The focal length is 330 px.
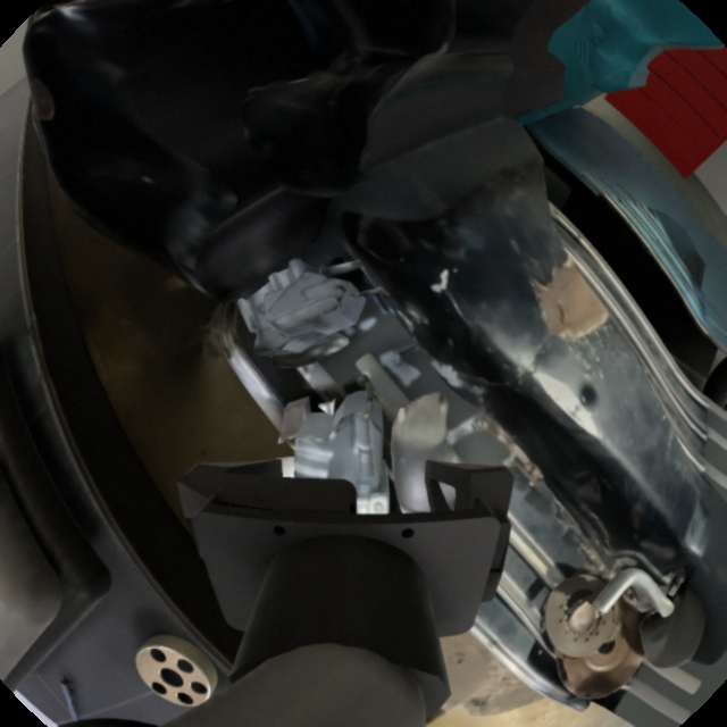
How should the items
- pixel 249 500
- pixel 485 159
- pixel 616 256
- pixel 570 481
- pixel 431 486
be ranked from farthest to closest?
1. pixel 616 256
2. pixel 570 481
3. pixel 485 159
4. pixel 431 486
5. pixel 249 500

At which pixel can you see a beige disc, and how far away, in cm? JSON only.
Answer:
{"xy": [144, 656], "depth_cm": 22.2}

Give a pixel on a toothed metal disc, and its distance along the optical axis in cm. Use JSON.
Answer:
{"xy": [558, 625], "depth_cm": 20.6}

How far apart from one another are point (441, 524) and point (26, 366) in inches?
23.31

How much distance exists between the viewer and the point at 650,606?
180 millimetres

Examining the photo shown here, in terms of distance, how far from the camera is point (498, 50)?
0.112 meters

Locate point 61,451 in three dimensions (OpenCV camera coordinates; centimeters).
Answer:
(-40.5, 11.8, 30.4)

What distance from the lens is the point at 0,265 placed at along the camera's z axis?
1.169ft

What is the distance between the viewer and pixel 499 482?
0.121 meters

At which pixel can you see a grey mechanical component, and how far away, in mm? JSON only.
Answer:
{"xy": [290, 314], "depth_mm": 224}

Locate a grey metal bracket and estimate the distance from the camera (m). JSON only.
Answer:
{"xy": [657, 599], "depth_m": 0.153}

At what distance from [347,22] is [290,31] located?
2.9 centimetres

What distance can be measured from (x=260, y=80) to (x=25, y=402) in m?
0.533

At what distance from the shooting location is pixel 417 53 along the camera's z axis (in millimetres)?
110

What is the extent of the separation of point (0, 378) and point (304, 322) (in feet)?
1.427

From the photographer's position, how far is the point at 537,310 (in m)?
0.244

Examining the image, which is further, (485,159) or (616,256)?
(616,256)

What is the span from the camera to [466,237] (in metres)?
0.209

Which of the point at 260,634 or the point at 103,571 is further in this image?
the point at 103,571

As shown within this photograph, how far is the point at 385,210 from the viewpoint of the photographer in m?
0.225

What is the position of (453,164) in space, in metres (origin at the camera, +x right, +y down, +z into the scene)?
(0.066, -0.146, 0.207)
